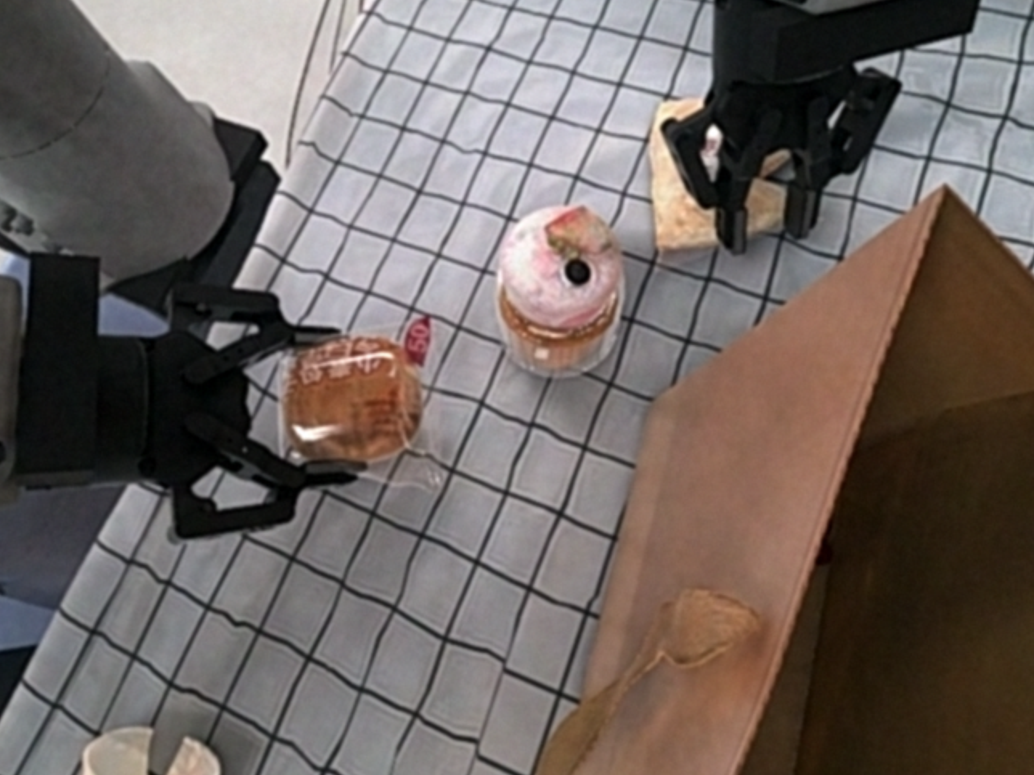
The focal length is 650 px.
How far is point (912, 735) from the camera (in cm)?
27.2
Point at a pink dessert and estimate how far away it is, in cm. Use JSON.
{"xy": [572, 251], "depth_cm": 36.3}
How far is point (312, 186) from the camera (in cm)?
53.2
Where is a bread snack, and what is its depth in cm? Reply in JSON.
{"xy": [346, 389], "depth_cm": 36.6}
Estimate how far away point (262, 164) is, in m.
0.552
